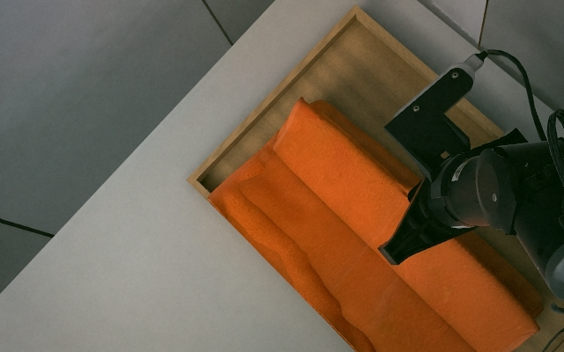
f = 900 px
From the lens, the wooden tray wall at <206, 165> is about 98.6 centimetres away.
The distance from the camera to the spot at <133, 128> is 131.7 centimetres.
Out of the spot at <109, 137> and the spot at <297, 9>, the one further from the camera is the spot at <109, 137>.
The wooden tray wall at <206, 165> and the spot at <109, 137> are 34.2 centimetres apart.
